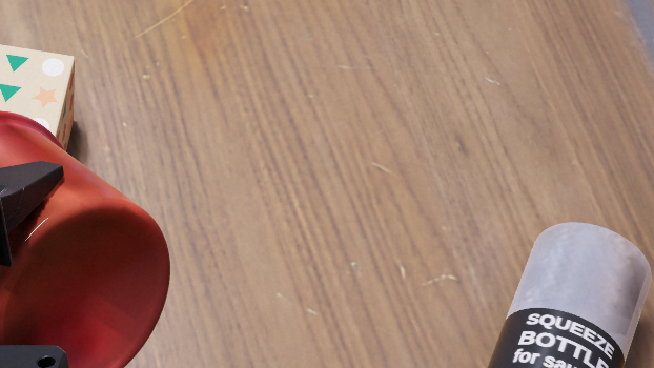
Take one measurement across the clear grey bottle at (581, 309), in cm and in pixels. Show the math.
Actual span ≈ 6.1 cm
Edge pixels: (517, 288), (636, 327)
Apparent span = √((636 - 517)² + (327 - 288)²) = 125 px
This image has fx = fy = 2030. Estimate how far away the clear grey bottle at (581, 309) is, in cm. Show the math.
Depth = focal length × actual span / apparent span = 2030 × 6.1 / 125 = 99.1 cm
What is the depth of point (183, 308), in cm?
102.0
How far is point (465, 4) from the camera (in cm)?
116.0
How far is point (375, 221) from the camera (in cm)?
106.5
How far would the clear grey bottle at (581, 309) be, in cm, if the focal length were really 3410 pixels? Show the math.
Depth = focal length × actual span / apparent span = 3410 × 6.1 / 125 = 166.4 cm
